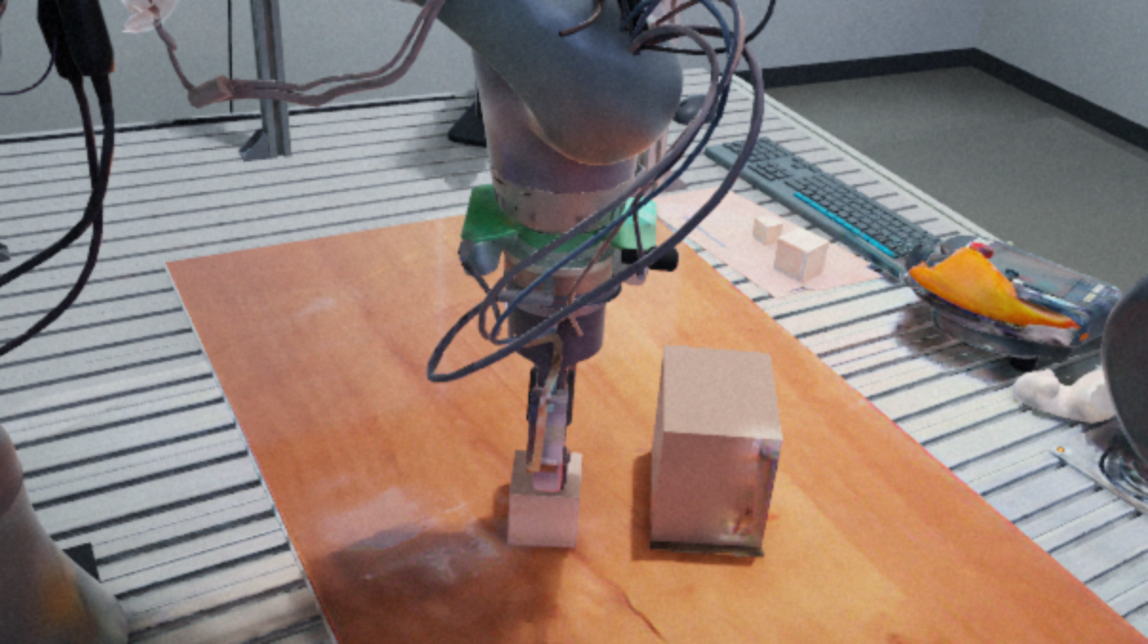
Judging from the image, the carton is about 18.6 cm long.
